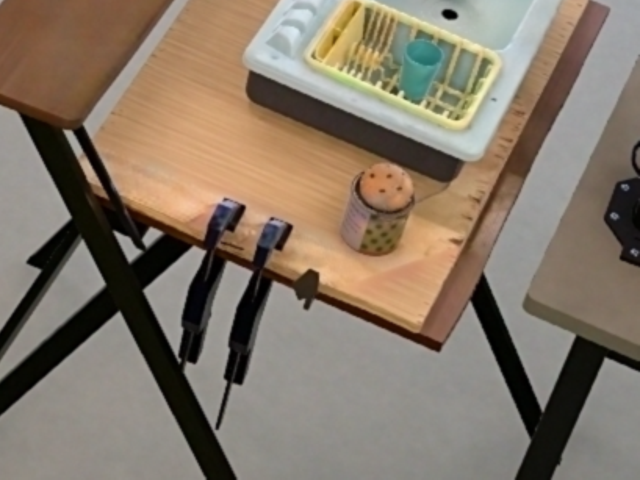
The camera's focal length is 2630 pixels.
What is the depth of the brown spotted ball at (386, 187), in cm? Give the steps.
Actual size ≈ 5.2 cm
Opposite edges: (360, 183), (412, 191)
Apparent size = sqrt((412 - 360)^2 + (191 - 183)^2) = 53 px
Distance = focal length * actual size / apparent size = 2630 * 5.2 / 53 = 258.0 cm
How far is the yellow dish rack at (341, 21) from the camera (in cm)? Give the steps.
Actual size ≈ 18.4 cm
Opposite edges: (321, 25), (485, 96)
Apparent size = sqrt((485 - 321)^2 + (96 - 25)^2) = 179 px
Distance = focal length * actual size / apparent size = 2630 * 18.4 / 179 = 270.3 cm
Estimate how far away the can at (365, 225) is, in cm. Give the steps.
Actual size ≈ 6.1 cm
Opposite edges: (342, 218), (401, 236)
Apparent size = sqrt((401 - 342)^2 + (236 - 218)^2) = 62 px
Distance = focal length * actual size / apparent size = 2630 * 6.1 / 62 = 258.8 cm
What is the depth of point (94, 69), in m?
2.604
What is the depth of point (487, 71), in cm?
271.8
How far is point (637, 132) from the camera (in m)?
2.848
